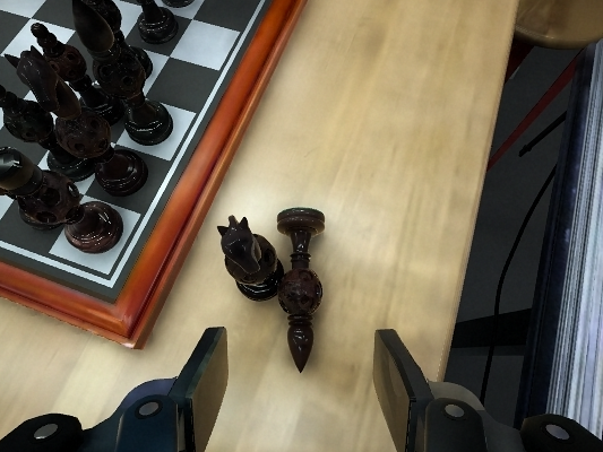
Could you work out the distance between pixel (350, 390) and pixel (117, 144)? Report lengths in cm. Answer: 21.3cm
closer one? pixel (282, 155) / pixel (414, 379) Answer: Pixel (414, 379)
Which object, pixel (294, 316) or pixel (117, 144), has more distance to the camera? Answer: Pixel (117, 144)
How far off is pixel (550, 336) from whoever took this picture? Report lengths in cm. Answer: 30.2cm
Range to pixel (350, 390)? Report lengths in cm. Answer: 20.1cm
